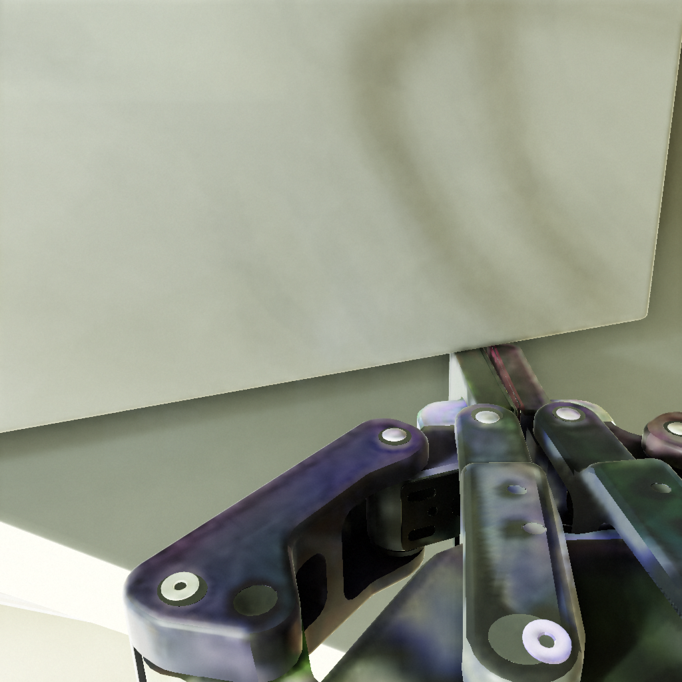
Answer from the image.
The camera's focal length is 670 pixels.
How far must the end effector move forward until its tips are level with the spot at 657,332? 3.1 centimeters
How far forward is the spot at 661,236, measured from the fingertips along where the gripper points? 2.9 centimeters
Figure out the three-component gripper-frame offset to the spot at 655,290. right 5.4 centimeters, up 1.4 centimeters, forward 3.0 centimeters
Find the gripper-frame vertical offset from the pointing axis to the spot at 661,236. up 3.0 centimeters
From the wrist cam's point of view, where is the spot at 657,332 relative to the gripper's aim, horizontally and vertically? right 5.8 centimeters, up 0.1 centimeters
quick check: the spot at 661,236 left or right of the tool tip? right
